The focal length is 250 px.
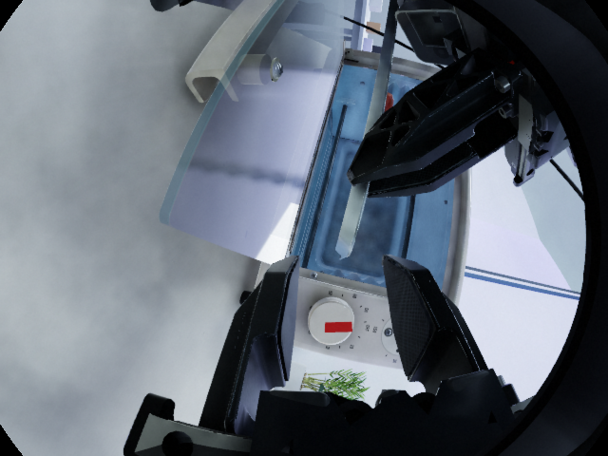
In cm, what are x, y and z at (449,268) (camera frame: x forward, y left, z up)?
(17.8, -11.9, -3.3)

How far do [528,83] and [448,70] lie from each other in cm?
3.1

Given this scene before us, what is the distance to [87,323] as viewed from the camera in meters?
0.060

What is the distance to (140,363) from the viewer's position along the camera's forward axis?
90mm

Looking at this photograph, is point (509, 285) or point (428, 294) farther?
point (509, 285)

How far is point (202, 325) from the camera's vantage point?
15.1 cm

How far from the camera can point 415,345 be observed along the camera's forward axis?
2.48 inches

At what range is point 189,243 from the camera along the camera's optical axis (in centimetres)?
12.2

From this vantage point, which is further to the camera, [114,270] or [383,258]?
[383,258]

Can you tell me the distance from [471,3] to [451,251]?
208mm

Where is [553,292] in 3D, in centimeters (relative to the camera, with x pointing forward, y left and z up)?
(91.4, -148.3, -38.1)

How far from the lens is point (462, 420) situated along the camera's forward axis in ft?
0.066

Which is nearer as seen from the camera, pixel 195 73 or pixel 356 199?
pixel 195 73

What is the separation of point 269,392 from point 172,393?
0.146m

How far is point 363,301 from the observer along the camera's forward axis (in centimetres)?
17.3

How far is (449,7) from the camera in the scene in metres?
0.070

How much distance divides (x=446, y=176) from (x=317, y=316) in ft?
0.380
